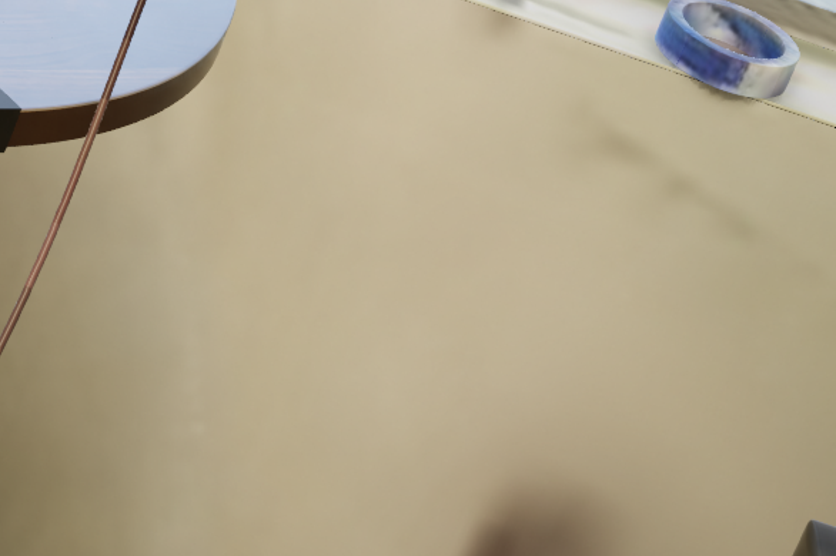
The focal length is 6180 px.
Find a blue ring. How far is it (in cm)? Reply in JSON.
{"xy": [709, 16], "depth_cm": 441.7}
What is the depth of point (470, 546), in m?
4.515
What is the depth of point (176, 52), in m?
3.543
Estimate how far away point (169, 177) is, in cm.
441.6
